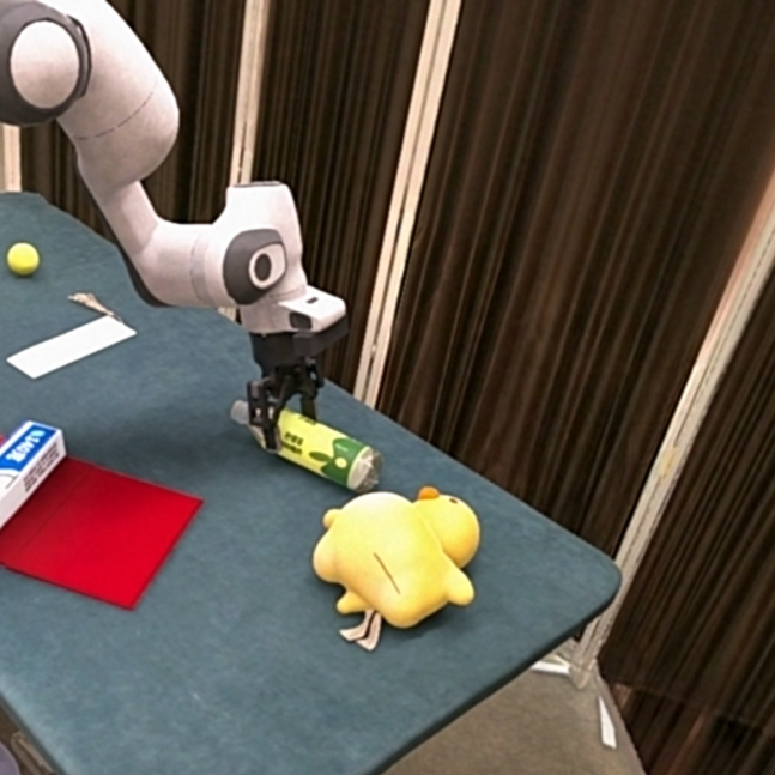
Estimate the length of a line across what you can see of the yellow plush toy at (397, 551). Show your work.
Physical size ≈ 14.6 cm
Endpoints: (371, 494), (426, 615)
Size in pixels = √((426 - 371)² + (615 - 494)²) = 133 px
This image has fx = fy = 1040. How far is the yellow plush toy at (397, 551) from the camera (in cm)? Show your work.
Depth = focal length × physical size / size in pixels = 1040 × 14.6 / 133 = 114.2 cm
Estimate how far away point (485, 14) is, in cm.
164.6
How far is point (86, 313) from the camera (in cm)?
167.9
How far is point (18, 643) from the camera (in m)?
1.080
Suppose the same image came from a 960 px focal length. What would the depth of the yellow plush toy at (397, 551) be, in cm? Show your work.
Depth = focal length × physical size / size in pixels = 960 × 14.6 / 133 = 105.4 cm
